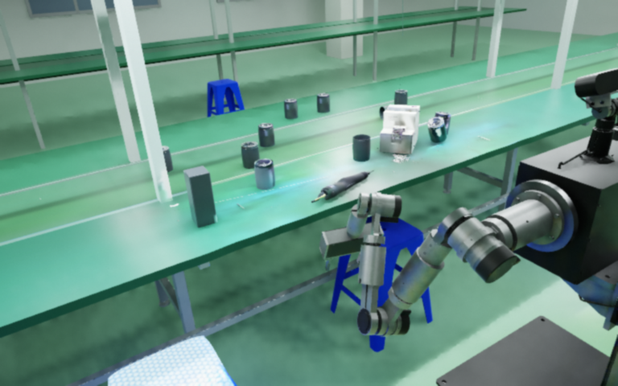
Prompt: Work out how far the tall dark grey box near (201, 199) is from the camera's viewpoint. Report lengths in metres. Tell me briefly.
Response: It's 1.33 metres away.

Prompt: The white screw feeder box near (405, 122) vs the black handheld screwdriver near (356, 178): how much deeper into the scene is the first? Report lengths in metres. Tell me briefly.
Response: It's 0.25 metres deeper.

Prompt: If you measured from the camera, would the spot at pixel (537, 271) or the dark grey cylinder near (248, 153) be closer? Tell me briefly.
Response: The dark grey cylinder near (248, 153) is in front.

